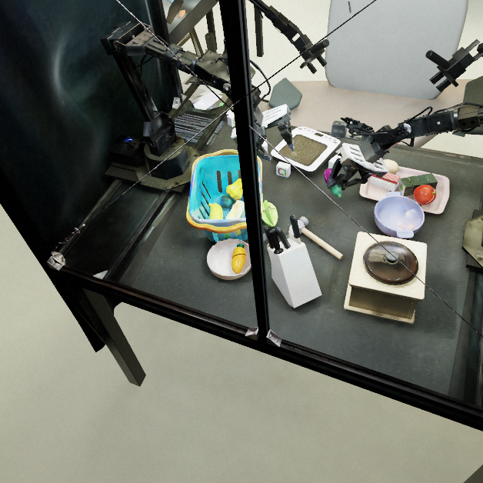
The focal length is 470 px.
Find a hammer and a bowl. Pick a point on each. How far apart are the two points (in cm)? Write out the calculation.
Hammer: at (313, 237), depth ≈ 122.0 cm
Bowl: at (402, 224), depth ≈ 123.1 cm
Offset across the image ≈ 23.8 cm
Depth offset = 123.1 - 122.0 = 1.1 cm
Straight-line distance = √(offset across the image² + depth offset²) = √(23.8² + 1.1²) = 23.8 cm
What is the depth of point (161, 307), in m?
1.147
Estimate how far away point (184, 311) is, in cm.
111.5
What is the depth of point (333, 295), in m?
1.117
